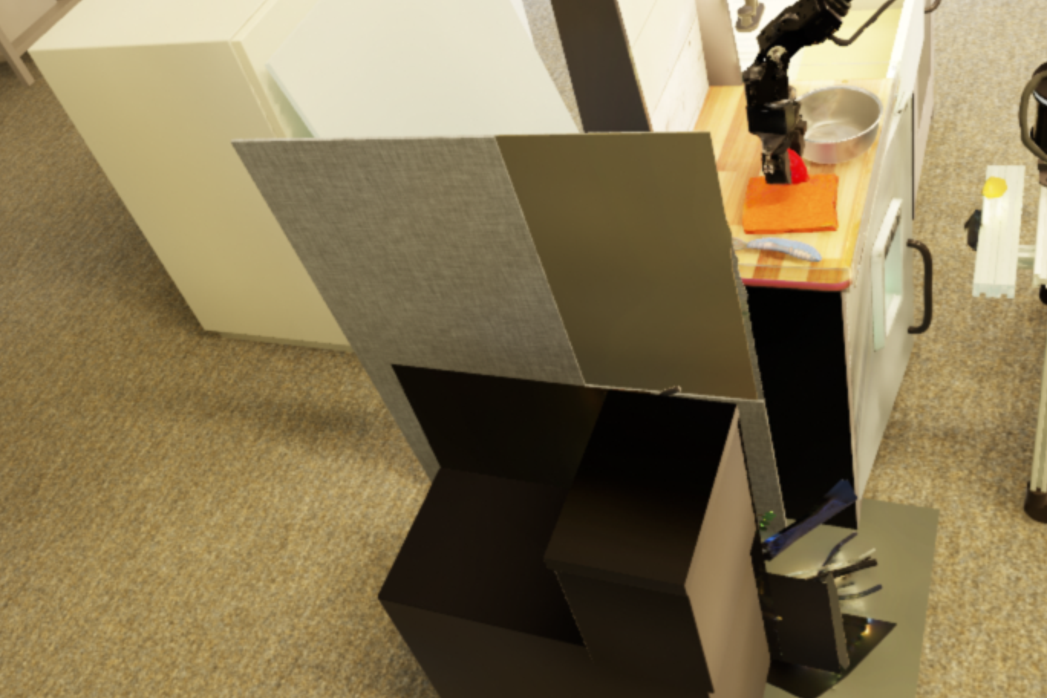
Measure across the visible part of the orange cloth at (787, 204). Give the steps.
Physical size ≈ 10.7 cm
Edge pixels: (742, 206), (837, 202)
Size in pixels = √((837 - 742)² + (206 - 202)²) = 95 px
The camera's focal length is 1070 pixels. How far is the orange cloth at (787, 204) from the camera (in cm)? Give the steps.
Distance = focal length · physical size / size in pixels = 1070 · 10.7 / 95 = 120.5 cm
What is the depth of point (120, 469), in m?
2.071
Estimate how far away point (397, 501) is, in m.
1.818
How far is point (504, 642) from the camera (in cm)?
122.9
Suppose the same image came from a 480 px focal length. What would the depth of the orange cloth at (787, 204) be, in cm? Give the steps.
Distance = focal length · physical size / size in pixels = 480 · 10.7 / 95 = 54.1 cm
